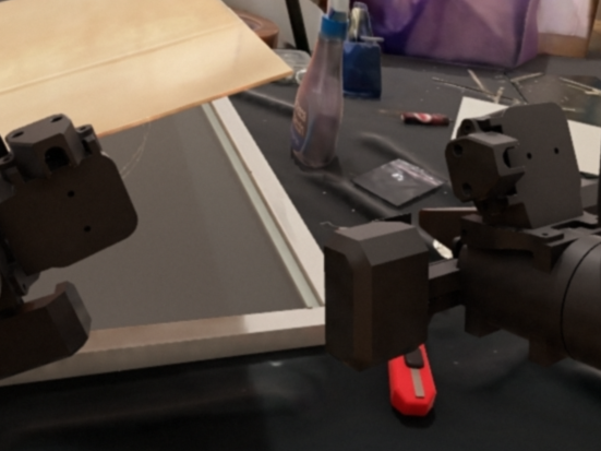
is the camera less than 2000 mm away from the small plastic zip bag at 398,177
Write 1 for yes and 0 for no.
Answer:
1
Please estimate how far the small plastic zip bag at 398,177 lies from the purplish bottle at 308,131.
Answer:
116 mm
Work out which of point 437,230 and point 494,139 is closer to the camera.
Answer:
point 494,139
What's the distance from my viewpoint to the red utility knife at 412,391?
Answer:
542 mm
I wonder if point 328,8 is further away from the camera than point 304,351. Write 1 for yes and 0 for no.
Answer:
1
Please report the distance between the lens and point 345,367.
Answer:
584 mm
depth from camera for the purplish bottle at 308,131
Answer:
851 mm
